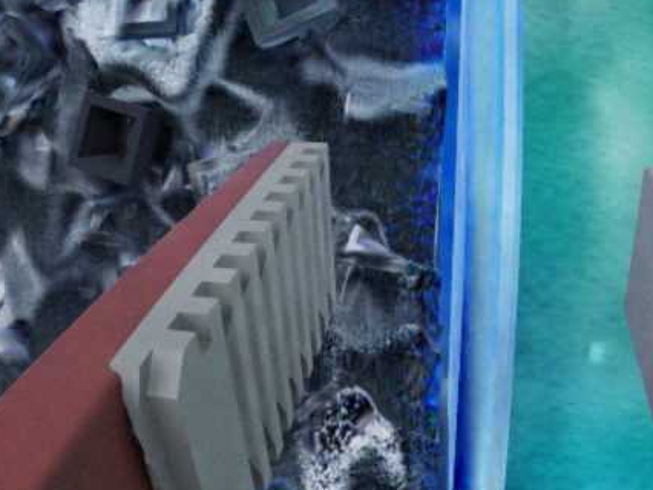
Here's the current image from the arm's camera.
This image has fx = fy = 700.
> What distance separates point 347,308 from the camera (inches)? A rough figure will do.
4 inches
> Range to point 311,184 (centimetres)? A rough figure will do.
7 centimetres
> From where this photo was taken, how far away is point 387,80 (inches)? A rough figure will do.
4 inches
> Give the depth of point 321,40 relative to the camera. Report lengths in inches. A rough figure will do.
4 inches
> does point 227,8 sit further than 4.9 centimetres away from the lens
yes
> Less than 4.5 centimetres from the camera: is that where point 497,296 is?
no
